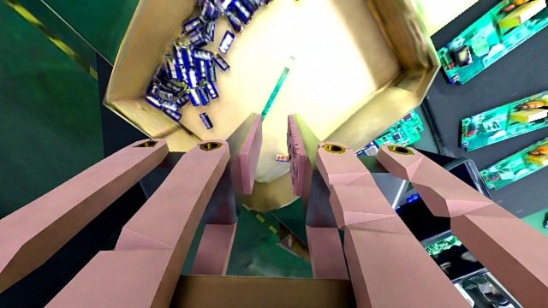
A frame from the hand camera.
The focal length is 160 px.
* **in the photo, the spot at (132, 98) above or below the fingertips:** Above
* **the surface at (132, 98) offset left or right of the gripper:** Left 14 cm
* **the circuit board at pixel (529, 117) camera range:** 17 cm
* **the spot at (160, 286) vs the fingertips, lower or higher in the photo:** Lower
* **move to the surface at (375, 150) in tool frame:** Right 12 cm, then down 5 cm, then forward 7 cm
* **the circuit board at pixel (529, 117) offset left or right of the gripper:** Right 26 cm
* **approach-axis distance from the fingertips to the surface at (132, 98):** 6 cm
